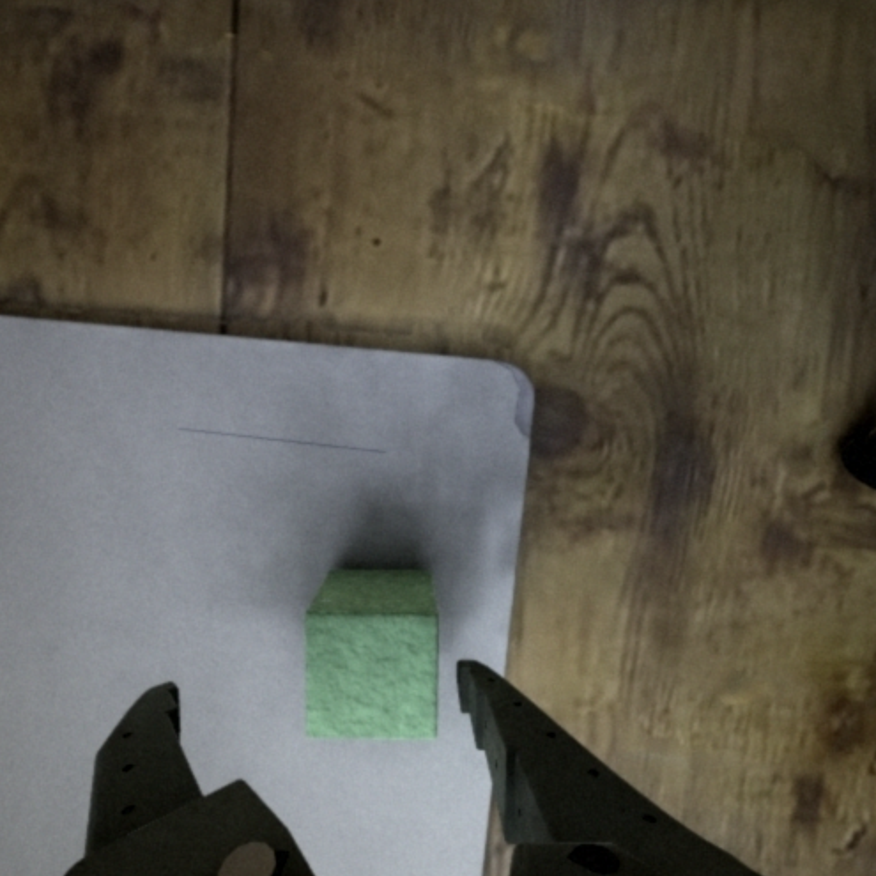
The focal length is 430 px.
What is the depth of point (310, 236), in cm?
14.6
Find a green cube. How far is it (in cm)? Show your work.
Pixel: (344, 632)
Endpoints: (304, 654), (438, 654)
Apparent size = 438 - 304 = 134 px
Real size ≈ 3.4 cm
Distance from the camera = focal length · real size / apparent size = 430 · 3.4 / 134 = 10.9 cm
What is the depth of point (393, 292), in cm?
14.7
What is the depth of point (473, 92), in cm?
14.3
